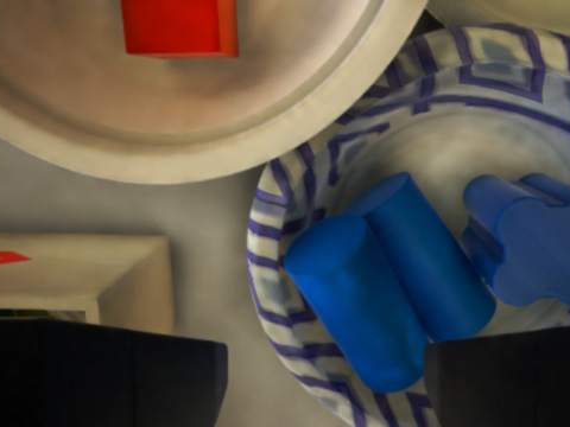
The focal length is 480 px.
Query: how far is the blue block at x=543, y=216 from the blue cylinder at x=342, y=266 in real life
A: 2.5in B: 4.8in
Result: A
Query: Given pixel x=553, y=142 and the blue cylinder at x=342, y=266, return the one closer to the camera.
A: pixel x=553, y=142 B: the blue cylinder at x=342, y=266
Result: B
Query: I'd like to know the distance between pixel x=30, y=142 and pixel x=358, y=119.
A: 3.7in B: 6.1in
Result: A
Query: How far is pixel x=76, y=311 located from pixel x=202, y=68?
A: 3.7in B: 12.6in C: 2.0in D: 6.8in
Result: A
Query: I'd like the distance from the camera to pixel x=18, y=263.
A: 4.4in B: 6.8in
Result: B
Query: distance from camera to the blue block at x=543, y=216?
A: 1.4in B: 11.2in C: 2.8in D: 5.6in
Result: D
